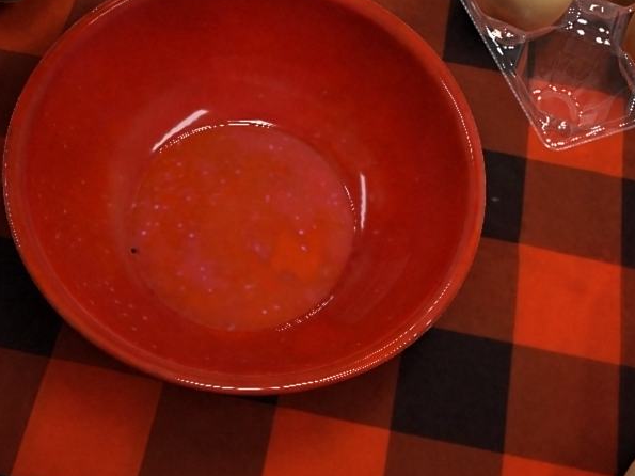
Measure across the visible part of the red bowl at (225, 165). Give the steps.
Actual size ≈ 16.1 cm
Edge pixels: (3, 180), (485, 180)
Size in pixels = 485 - 3 = 482 px
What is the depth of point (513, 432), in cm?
35.6
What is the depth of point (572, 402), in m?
0.36
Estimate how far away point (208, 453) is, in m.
0.34
